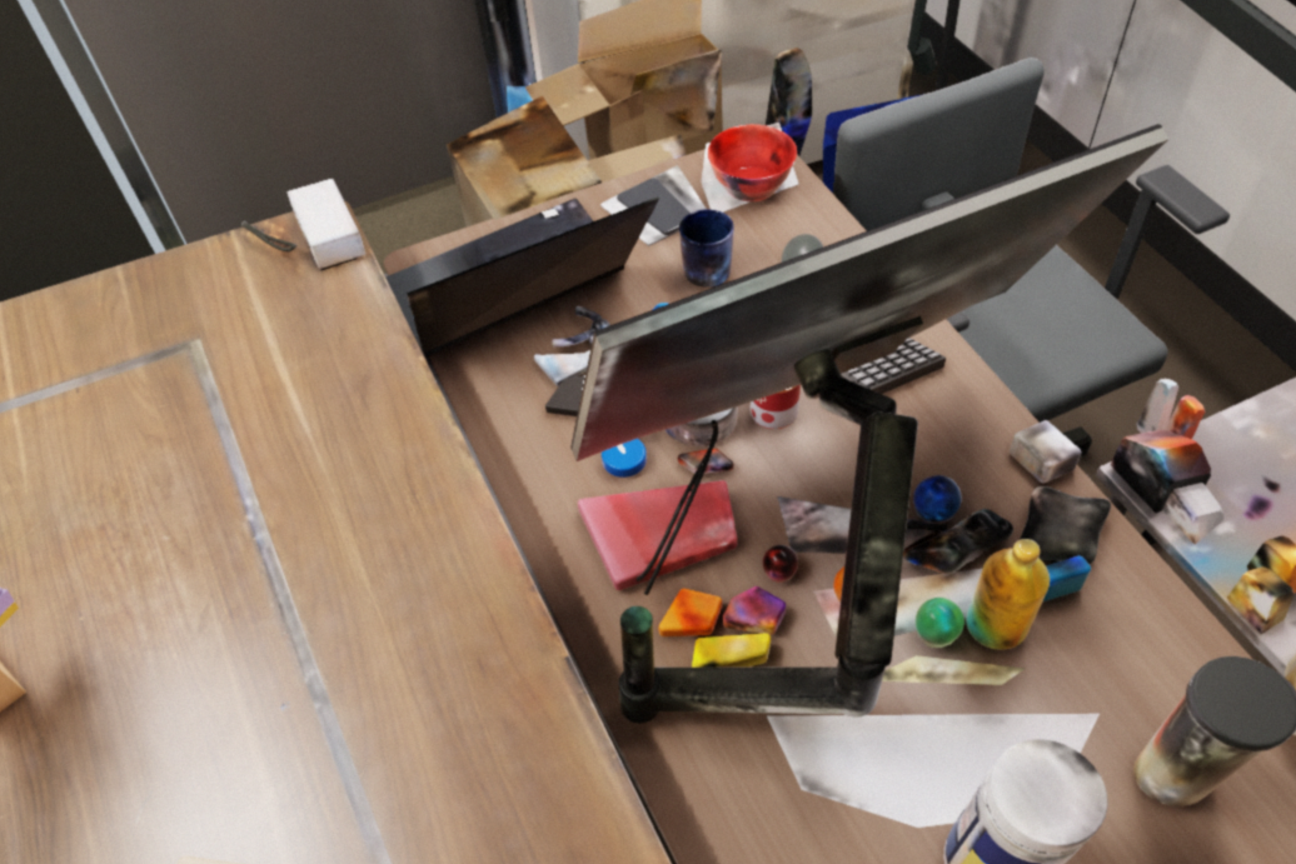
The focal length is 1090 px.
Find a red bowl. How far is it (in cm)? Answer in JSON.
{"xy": [753, 173], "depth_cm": 185.7}
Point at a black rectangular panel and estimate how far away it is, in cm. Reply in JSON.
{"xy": [474, 293], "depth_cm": 153.4}
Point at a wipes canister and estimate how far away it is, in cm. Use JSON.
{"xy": [1005, 818], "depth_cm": 100.2}
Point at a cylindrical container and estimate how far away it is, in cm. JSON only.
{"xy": [1179, 770], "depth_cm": 114.0}
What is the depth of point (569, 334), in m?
1.67
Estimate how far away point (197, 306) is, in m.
1.56
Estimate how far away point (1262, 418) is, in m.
1.52
